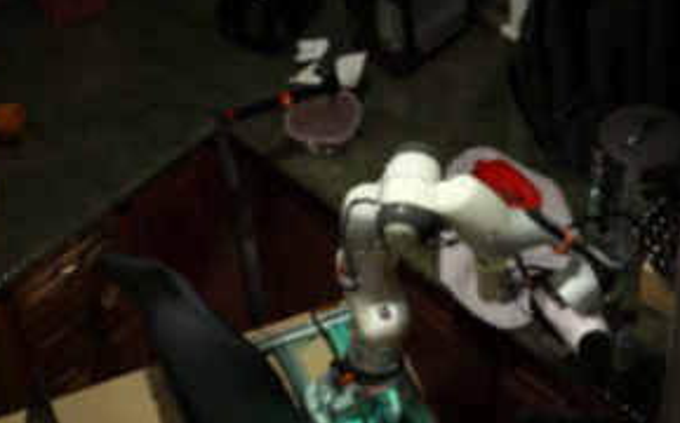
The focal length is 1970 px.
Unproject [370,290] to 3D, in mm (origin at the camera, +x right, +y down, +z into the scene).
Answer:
(60, 156, 3885)

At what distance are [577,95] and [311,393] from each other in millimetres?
946

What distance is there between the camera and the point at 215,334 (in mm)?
4122

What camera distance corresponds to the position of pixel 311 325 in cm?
433.2

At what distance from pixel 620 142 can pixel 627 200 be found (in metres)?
0.14

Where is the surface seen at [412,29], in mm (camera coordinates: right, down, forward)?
(170, -426, 4596)

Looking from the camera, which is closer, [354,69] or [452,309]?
[452,309]

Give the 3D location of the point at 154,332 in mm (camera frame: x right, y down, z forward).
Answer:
(-398, 259, 4206)

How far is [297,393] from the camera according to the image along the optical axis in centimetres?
421.6

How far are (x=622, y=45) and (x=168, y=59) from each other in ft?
3.71

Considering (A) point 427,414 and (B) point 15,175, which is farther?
(B) point 15,175

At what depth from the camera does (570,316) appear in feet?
12.47

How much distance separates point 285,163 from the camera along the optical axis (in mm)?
4532

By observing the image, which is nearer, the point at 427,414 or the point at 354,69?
the point at 427,414

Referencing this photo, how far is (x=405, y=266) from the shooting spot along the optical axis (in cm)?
439.0

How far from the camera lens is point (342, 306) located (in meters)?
4.36

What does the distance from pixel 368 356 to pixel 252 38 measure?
3.464ft

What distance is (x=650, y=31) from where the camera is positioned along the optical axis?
4229mm

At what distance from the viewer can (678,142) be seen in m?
4.05

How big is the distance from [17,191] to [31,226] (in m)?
0.12

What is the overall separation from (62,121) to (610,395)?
58.38 inches
